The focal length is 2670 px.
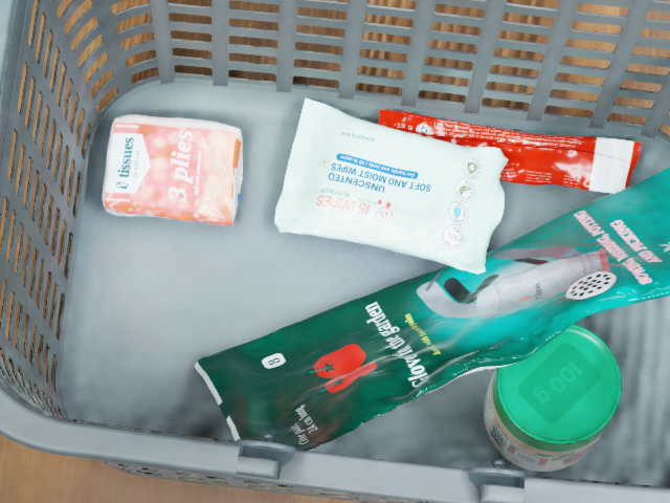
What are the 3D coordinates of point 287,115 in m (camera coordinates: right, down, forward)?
(-0.027, -0.078, 1.533)

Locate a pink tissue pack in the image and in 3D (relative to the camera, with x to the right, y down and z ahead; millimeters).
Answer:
(171, 160), at (-91, -51, 1492)

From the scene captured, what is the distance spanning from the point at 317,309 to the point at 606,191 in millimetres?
177

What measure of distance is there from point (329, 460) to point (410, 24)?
1.374 ft

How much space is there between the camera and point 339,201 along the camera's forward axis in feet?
4.894

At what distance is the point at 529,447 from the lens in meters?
1.425

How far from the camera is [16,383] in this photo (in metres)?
1.305

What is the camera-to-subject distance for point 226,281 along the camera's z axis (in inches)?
59.31

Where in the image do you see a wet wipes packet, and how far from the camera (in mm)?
(341, 176), 1495 mm

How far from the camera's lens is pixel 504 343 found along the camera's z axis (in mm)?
1402

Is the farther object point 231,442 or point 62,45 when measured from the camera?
point 62,45

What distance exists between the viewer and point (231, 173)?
149.8 cm

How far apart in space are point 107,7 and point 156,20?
0.039m

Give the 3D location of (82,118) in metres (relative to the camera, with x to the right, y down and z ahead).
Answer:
(-0.147, -0.077, 1.555)

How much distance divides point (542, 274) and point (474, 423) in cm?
10.0

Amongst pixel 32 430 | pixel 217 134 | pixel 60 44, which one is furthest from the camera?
pixel 217 134

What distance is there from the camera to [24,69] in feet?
5.124

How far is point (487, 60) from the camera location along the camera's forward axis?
1.453 meters

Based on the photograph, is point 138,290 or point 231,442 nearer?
point 231,442
